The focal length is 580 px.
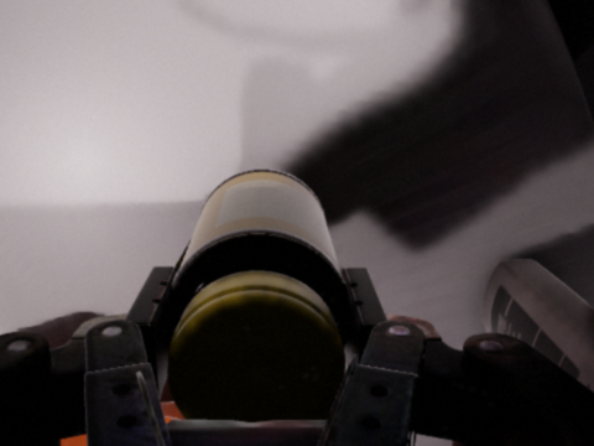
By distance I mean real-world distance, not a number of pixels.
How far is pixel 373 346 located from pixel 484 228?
165 mm

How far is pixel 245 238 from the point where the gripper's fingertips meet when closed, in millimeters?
33

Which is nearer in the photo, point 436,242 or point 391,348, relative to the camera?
point 391,348

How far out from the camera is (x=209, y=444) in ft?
0.30

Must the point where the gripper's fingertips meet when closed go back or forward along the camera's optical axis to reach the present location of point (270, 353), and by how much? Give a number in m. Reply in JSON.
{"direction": "back", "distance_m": 0.049}

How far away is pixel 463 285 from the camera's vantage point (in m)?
0.28

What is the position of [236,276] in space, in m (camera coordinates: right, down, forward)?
(-0.014, 0.012, 0.133)

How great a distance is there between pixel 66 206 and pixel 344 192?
0.405ft

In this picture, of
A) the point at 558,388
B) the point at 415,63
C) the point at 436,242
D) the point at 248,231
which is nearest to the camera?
the point at 558,388

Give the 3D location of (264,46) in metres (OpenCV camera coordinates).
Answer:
(-0.013, -0.072, 0.236)

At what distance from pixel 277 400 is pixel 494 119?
0.569 ft

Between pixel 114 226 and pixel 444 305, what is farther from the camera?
pixel 444 305

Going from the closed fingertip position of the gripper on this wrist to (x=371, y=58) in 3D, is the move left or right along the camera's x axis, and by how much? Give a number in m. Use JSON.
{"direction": "right", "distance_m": 0.042}

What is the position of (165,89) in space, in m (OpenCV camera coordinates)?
(-0.055, -0.055, 0.239)

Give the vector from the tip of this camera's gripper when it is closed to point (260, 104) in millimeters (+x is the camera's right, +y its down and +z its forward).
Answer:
(-4, -71, 70)

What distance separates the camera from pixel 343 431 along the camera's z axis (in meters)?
0.09

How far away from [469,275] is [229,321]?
0.18 m

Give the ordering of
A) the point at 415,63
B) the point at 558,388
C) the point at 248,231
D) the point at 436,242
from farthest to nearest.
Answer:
1. the point at 436,242
2. the point at 415,63
3. the point at 248,231
4. the point at 558,388

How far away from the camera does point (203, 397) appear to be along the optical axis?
12.8 centimetres

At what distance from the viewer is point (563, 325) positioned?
0.22 meters

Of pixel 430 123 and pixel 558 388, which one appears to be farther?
pixel 430 123

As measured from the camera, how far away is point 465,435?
123 mm

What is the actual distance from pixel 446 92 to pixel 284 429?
0.610 ft

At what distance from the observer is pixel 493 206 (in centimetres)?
26.5

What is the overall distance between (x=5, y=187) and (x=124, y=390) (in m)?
0.19

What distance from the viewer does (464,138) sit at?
254 mm

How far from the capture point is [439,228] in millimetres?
267
